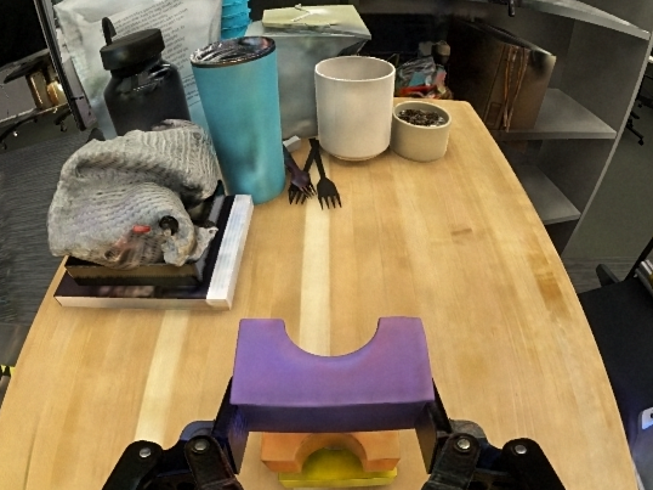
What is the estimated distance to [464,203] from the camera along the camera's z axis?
1.425ft

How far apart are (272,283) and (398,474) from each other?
0.675 ft

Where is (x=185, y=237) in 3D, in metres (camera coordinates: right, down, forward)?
(-0.116, -0.007, 0.298)

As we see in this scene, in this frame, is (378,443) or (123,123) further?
(123,123)

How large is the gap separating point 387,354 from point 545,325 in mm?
252

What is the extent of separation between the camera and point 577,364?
0.280 m

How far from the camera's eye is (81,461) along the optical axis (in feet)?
0.765

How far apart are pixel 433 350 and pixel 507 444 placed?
0.205m

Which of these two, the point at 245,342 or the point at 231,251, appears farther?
the point at 231,251

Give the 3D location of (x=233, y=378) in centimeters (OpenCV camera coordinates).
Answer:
(-3.5, 5.0, 13.5)

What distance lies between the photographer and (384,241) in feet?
1.292

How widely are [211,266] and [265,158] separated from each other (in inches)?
5.17

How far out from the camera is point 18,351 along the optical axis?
4.517ft

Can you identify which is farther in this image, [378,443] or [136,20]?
[136,20]

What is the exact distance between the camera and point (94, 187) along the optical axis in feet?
0.954

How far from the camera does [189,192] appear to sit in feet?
1.121

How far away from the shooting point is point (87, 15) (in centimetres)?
34.9

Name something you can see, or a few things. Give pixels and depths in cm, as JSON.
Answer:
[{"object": "brown box", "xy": [489, 50], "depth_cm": 77.1}, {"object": "small bowl", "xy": [408, 138], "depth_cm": 47.5}, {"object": "blue tumbler", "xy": [238, 136], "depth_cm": 37.1}, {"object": "purple block", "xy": [273, 383], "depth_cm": 13.4}, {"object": "gray knitted fabric", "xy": [147, 184], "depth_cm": 31.0}, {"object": "white cup", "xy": [361, 83], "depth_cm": 40.7}]
